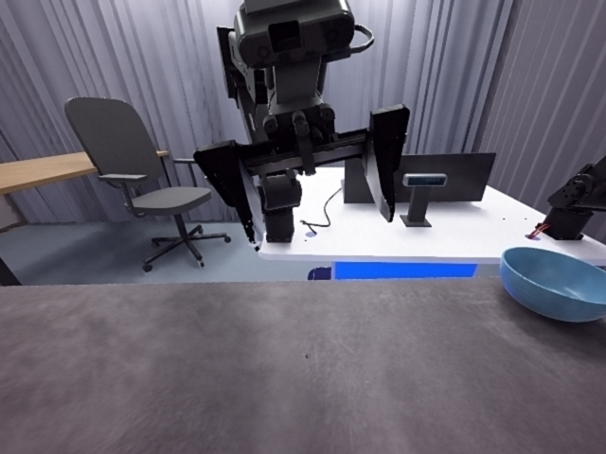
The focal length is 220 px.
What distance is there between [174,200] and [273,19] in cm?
174.4

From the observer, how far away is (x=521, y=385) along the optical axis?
7.62 inches

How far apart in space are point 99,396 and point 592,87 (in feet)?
7.052

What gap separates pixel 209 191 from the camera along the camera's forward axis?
1.818 metres

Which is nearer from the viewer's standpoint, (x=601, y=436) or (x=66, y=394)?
(x=601, y=436)

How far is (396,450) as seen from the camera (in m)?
0.166

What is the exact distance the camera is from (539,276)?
0.991 feet

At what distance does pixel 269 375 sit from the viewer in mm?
227

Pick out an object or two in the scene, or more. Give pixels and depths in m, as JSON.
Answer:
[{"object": "blue bowl", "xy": [569, 300], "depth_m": 0.216}]

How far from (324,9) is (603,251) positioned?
0.640 metres

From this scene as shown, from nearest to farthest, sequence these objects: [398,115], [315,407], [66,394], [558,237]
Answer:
[398,115], [315,407], [66,394], [558,237]

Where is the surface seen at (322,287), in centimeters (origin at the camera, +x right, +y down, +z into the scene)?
(3.3, 9.3, 33.8)

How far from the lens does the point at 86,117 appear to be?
1.452 meters

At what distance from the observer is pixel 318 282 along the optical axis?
1.144 ft

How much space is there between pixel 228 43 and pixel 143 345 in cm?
50.1

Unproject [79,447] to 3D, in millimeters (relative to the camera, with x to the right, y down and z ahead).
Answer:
(-175, 175, 192)

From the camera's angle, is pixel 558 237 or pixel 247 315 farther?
pixel 558 237

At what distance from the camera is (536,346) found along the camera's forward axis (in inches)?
8.85
